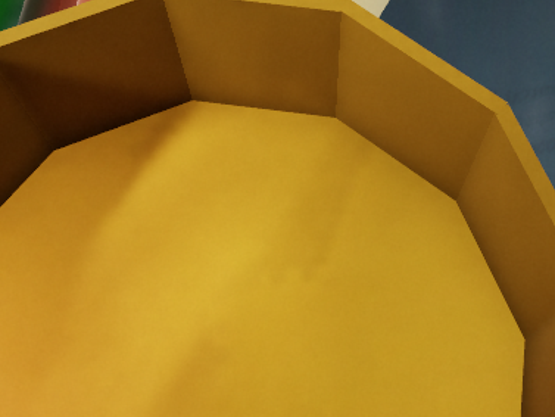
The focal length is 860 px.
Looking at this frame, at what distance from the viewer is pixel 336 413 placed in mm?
83

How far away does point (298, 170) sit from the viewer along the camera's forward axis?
92mm

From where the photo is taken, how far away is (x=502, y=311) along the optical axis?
0.281 ft

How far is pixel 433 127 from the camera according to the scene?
0.080 metres

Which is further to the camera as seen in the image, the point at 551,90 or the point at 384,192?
the point at 551,90

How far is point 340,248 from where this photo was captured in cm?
8.9

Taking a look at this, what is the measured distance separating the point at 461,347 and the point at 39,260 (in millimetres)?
44

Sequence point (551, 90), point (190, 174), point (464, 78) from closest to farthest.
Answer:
point (464, 78)
point (190, 174)
point (551, 90)

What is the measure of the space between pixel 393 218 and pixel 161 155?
0.084 ft

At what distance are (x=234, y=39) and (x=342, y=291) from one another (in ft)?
0.089

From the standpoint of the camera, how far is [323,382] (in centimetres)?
8.4

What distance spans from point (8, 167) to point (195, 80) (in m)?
0.021

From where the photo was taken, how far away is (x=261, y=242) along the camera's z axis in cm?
8.9

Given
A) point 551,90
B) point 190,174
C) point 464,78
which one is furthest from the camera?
point 551,90

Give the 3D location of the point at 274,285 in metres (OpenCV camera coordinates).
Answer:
(0.000, 0.008, 0.088)

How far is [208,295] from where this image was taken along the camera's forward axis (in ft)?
0.287

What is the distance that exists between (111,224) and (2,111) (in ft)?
0.054

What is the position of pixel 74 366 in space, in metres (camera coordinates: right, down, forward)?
(-0.020, 0.015, 0.086)

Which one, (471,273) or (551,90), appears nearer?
(471,273)

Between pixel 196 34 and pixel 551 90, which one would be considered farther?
pixel 551 90

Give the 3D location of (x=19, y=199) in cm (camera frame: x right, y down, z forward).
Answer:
(-2.7, -0.1, 9.2)

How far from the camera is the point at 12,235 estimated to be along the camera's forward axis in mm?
91
